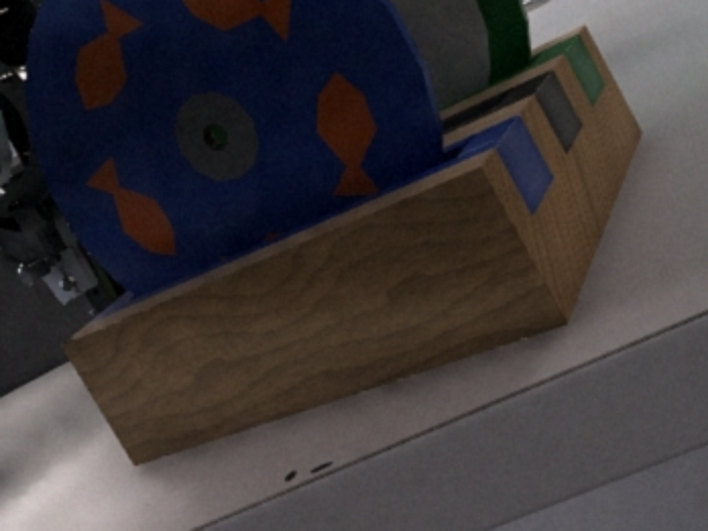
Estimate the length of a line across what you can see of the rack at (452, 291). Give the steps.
Physical size ≈ 17.8 cm
Edge pixels: (120, 443), (642, 132)
Size in pixels = sqrt((642 - 120)^2 + (443 - 132)^2) = 608 px
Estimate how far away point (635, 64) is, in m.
0.45
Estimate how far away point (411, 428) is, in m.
0.22
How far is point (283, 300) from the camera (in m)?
0.26
